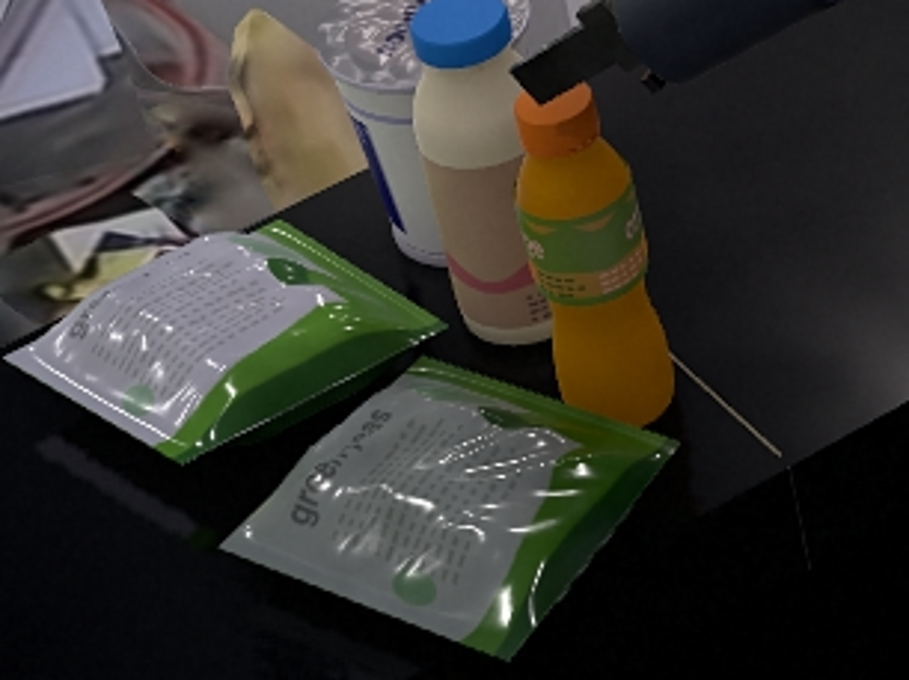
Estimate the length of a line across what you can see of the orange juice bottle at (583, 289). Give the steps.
Real size ~ 4.0 cm
Endpoints: (547, 297), (644, 276)
Apparent size = sqrt((644 - 547)**2 + (297 - 276)**2) = 99 px
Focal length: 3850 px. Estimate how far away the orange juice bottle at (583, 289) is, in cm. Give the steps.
Depth = focal length * real size / apparent size = 3850 * 4.0 / 99 = 155.6 cm
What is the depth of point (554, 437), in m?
1.540
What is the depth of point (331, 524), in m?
1.534
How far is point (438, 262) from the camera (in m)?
1.712
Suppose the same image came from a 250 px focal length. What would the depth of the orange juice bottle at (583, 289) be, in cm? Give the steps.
Depth = focal length * real size / apparent size = 250 * 4.0 / 99 = 10.1 cm
